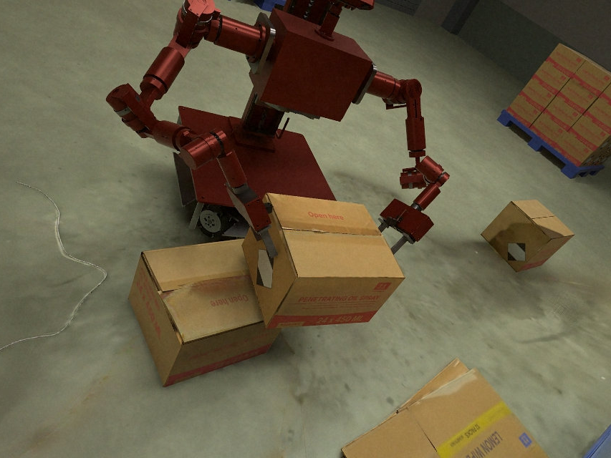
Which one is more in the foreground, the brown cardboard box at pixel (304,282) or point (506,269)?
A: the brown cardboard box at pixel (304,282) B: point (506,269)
A
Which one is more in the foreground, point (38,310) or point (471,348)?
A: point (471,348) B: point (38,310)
B
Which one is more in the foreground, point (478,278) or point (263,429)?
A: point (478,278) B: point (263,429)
B
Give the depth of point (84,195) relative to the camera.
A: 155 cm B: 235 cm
A
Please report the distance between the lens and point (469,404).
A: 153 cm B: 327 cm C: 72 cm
A
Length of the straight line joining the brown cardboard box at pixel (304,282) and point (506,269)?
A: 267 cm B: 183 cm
B
